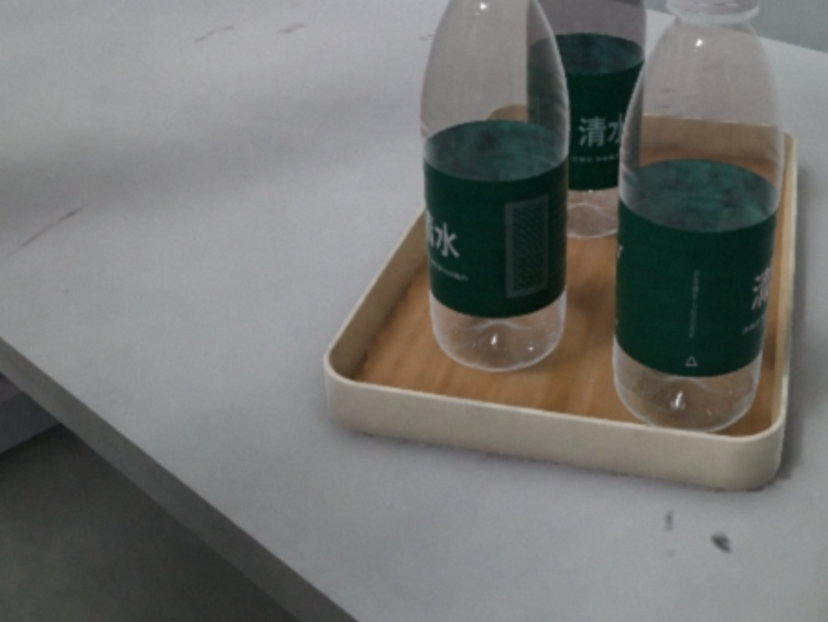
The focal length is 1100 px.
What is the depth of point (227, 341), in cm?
50.5
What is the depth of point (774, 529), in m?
0.399
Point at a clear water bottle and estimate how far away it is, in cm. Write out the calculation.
Pixel: (690, 114)
Edges: (618, 214), (776, 221)
Size in pixels = sqrt((776 - 618)^2 + (221 - 214)^2) = 158 px
Physical size: about 5.8 cm
Distance = focal length * physical size / size in pixels = 1100 * 5.8 / 158 = 40.4 cm
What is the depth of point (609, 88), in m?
0.536
